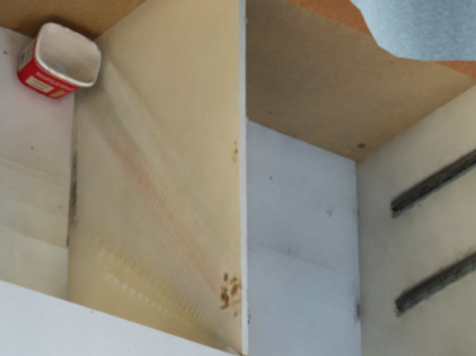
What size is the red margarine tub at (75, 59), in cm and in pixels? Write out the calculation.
Actual size ≈ 13.4 cm
Edge pixels: (27, 47), (96, 82)
Size in pixels = √((96 − 27)² + (82 − 47)²) = 77 px
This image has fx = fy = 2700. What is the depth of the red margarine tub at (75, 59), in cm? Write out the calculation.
Depth = focal length × actual size / size in pixels = 2700 × 13.4 / 77 = 469.9 cm
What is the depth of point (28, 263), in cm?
452.6
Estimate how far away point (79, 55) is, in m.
4.722
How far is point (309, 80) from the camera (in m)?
4.870
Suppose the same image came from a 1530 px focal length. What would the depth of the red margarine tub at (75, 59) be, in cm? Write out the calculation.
Depth = focal length × actual size / size in pixels = 1530 × 13.4 / 77 = 266.3 cm
